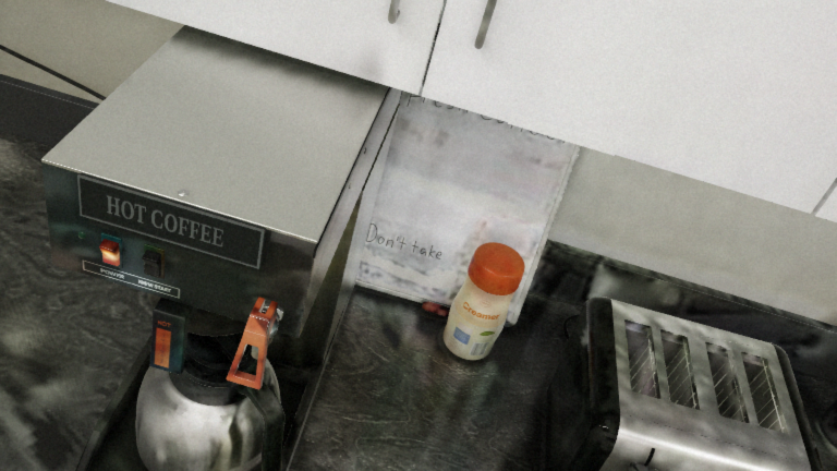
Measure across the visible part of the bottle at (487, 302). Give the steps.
True size: about 7.3 cm
Edge pixels: (459, 291), (507, 311)
Size in pixels = sqrt((507 - 459)^2 + (311 - 291)^2) = 52 px
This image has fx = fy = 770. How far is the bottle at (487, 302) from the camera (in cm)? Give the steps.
Depth = focal length * true size / size in pixels = 770 * 7.3 / 52 = 108.1 cm
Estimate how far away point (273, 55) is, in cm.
75.8
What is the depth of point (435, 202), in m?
1.129
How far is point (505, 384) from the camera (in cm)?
110.1
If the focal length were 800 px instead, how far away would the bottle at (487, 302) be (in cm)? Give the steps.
Depth = focal length * true size / size in pixels = 800 * 7.3 / 52 = 112.3 cm
